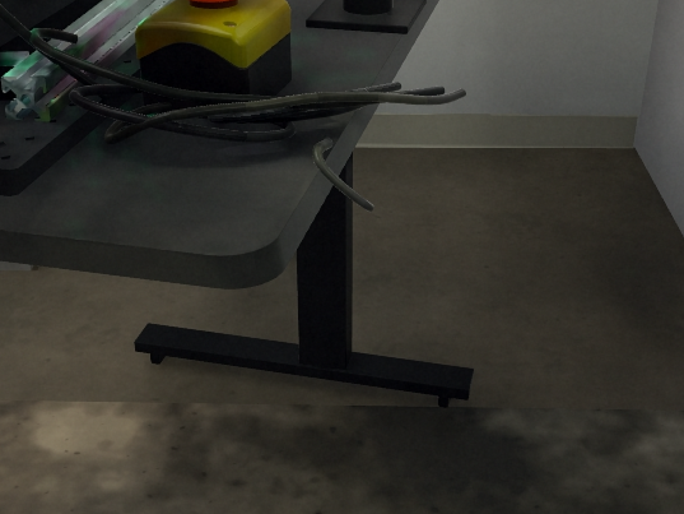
Input: So is pixel <334, 18> further from the camera than 400 millimetres, would you say? Return a boolean.
Output: true
Input: I want to know how far pixel <438, 93> is from the camera. Use mm.
Output: Roughly 636 millimetres.
Input: What's the distance to pixel <400, 490> from the camera position? Use mm.
Output: Around 1597 millimetres.
Input: Say the depth of pixel <255, 26>. Use mm.
Output: 607 millimetres or so.
Input: What depth would a depth sensor at the camera report for pixel <122, 293>? Use mm.
Output: Around 2095 millimetres.
Input: How far from the camera would you say pixel <378, 429> is? Use mm.
Output: Roughly 1725 millimetres.
Input: the camera and pixel <451, 96> less than 1500 millimetres apart? Return a boolean.
Output: true
Input: how far pixel <438, 93> from pixel <378, 429>
Use mm.
Output: About 1154 millimetres, straight-line.
